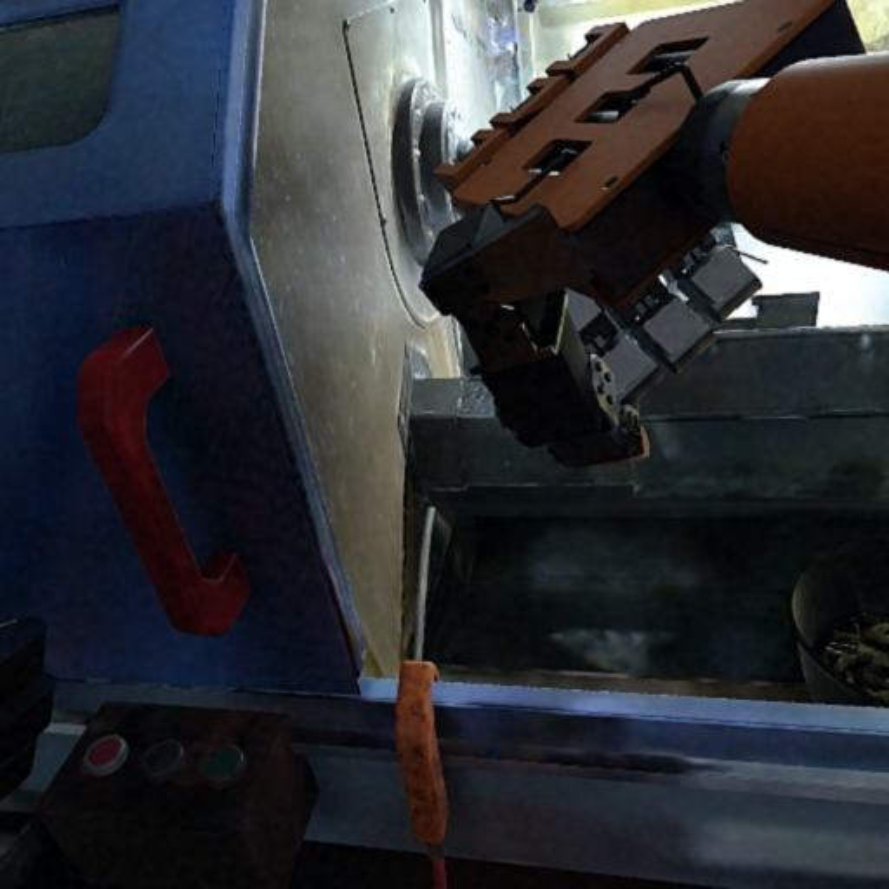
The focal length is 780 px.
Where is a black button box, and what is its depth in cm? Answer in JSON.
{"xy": [167, 799], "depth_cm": 52.3}
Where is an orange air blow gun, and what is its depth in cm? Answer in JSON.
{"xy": [424, 816], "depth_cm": 53.2}
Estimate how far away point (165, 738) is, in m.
0.566
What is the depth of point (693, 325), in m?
0.425
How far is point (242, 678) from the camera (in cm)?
55.6
